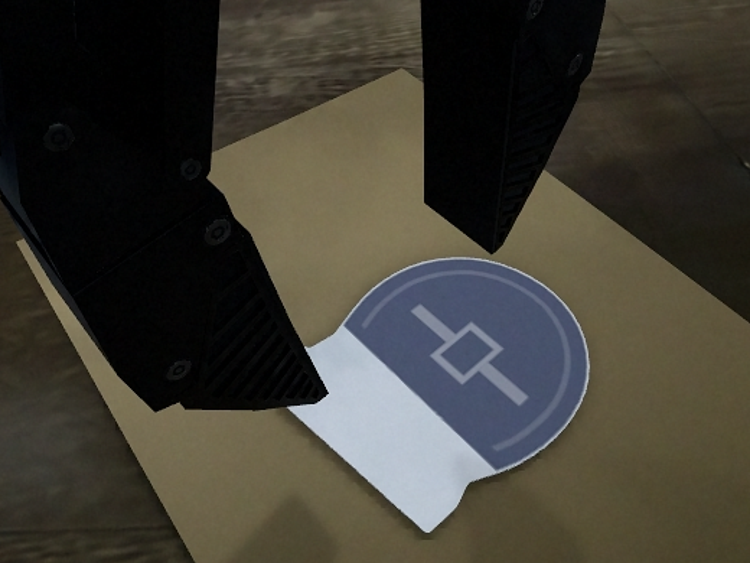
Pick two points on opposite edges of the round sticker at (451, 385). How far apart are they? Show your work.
Physical size ~ 10.0 cm
Edge pixels: (370, 291), (519, 463)
Apparent size = sqrt((519 - 370)**2 + (463 - 291)**2) = 228 px
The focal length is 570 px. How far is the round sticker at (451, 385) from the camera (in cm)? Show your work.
Depth = focal length * physical size / apparent size = 570 * 10.0 / 228 = 25.0 cm
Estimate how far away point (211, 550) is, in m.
0.208
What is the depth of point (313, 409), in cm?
23.4
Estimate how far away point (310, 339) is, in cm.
25.8
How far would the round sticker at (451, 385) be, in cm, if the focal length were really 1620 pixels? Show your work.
Depth = focal length * physical size / apparent size = 1620 * 10.0 / 228 = 71.1 cm
